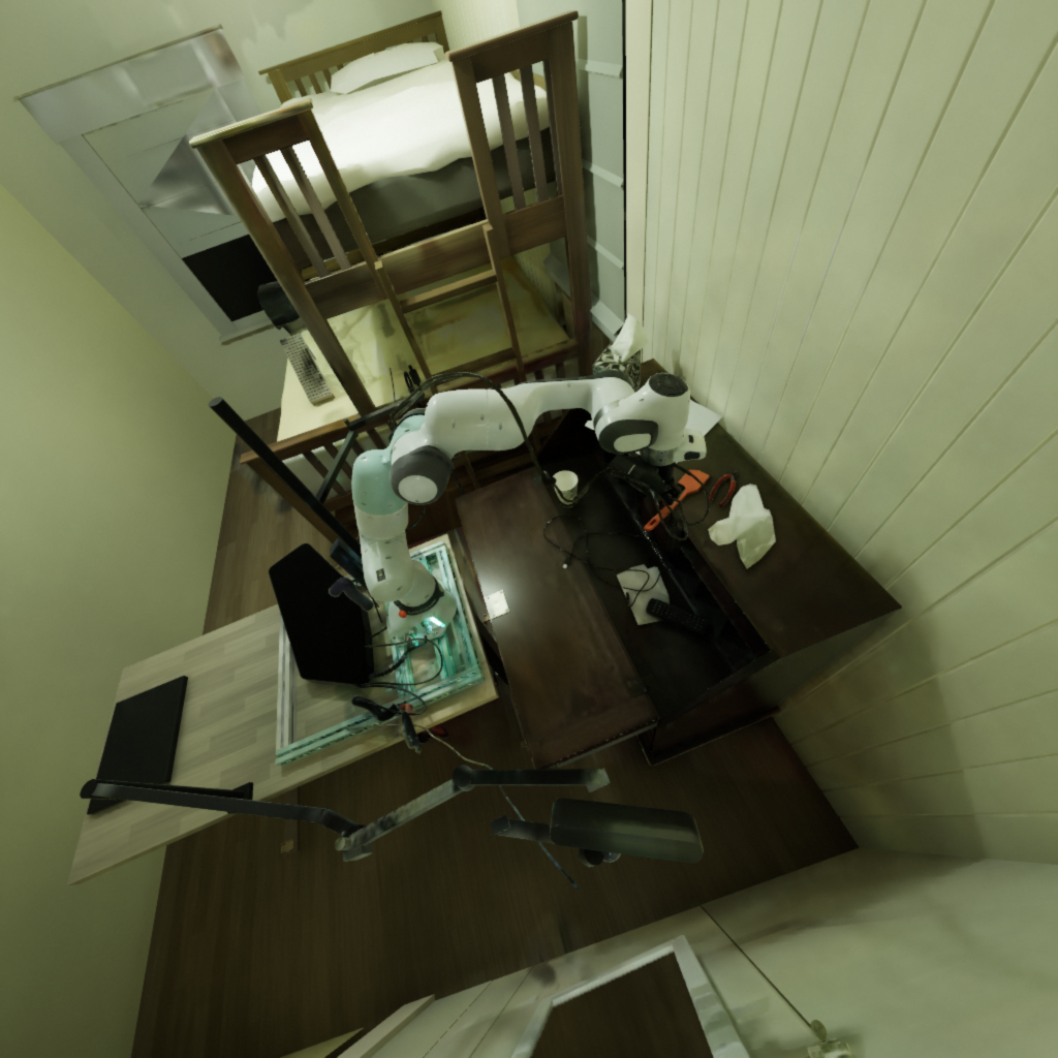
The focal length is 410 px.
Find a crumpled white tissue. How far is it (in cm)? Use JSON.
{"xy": [759, 533], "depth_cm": 95.4}
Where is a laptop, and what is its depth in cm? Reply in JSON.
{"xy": [148, 749], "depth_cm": 123.4}
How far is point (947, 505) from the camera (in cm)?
69.5
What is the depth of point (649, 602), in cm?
117.8
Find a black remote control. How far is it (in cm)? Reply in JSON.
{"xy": [691, 625], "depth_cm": 111.4}
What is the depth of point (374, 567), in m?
0.937
